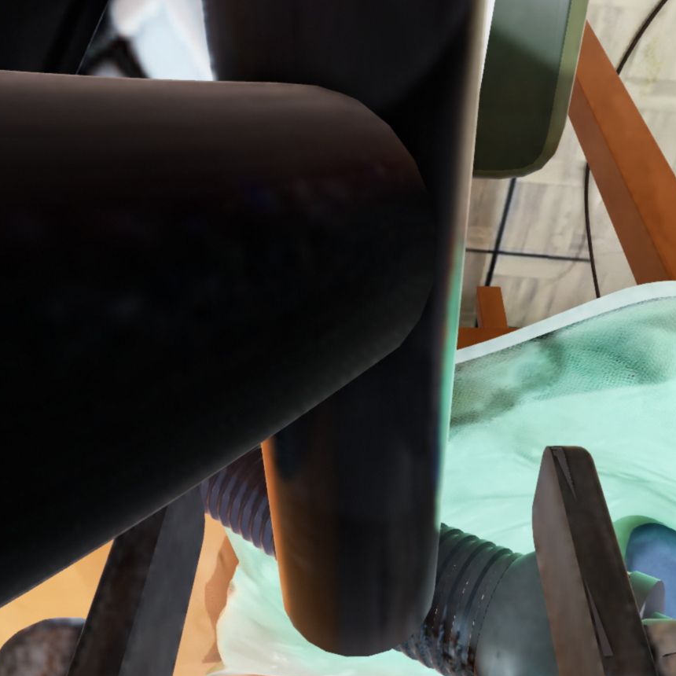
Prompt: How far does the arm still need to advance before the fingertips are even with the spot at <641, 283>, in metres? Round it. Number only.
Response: 0.30

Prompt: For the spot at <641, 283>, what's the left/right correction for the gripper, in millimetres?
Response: right by 174

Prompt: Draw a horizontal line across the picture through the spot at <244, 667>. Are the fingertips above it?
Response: yes

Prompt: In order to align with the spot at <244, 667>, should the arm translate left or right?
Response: left

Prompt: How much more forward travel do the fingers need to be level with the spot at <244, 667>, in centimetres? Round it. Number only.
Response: 12

